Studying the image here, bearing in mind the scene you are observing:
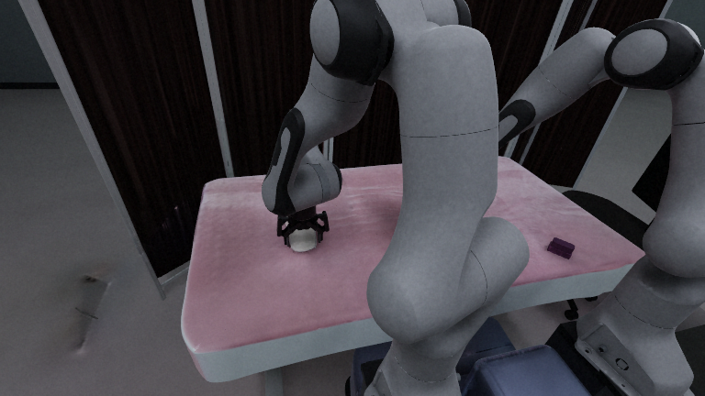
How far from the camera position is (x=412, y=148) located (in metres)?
0.347

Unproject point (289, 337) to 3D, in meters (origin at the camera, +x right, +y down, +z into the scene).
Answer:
(-0.144, 0.320, 0.716)

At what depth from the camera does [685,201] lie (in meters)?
0.507

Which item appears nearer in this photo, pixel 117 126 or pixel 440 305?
pixel 440 305

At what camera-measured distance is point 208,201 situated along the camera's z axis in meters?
1.085

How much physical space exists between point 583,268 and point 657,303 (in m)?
0.371

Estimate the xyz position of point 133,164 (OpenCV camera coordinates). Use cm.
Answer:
(-82.6, -12.6, 118.1)

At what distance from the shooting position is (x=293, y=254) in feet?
2.967

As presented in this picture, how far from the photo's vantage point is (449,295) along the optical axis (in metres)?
0.348

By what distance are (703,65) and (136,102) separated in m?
1.446

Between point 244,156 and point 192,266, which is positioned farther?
point 244,156

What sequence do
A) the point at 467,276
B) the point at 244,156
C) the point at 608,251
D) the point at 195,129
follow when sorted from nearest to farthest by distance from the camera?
the point at 467,276
the point at 608,251
the point at 195,129
the point at 244,156

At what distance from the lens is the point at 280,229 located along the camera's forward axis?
2.843ft

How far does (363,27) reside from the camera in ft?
1.042

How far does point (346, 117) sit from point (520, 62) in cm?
135.0

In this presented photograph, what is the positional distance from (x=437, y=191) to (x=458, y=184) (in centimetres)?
2.3

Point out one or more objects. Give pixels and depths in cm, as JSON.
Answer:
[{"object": "purple block", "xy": [556, 243], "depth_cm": 96.6}]

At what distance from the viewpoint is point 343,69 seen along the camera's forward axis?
1.150ft
